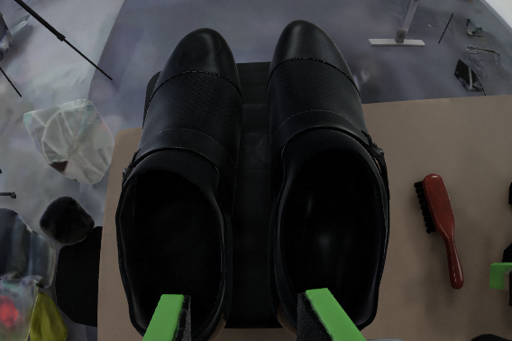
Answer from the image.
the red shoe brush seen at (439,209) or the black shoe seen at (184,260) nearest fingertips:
black shoe
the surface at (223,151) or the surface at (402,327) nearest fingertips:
surface at (223,151)
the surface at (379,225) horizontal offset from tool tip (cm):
9.7 right
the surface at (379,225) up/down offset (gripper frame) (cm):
0.3 up
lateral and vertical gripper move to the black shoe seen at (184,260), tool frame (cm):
3.6 left and 3.0 down
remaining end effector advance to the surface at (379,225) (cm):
8.5
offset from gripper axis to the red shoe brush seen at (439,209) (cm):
25.3 right and 2.1 down
